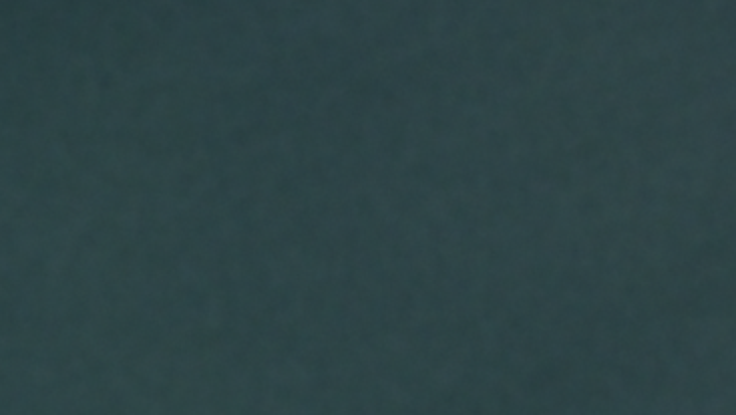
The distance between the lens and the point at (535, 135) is 1.71 m.
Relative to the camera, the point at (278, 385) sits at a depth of 1.69 m.
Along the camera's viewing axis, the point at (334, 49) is 1.72 m out.
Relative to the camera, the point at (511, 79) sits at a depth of 1.72 m.
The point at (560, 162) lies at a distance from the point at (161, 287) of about 0.14 m.
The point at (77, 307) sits 1.69 m from the camera.
